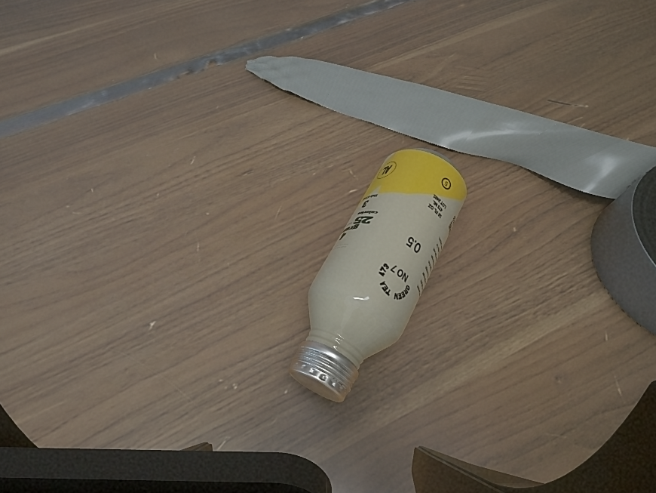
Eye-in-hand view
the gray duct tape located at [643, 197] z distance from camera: 331 mm
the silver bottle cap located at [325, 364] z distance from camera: 257 mm
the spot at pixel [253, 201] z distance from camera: 367 mm
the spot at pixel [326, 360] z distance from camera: 259 mm
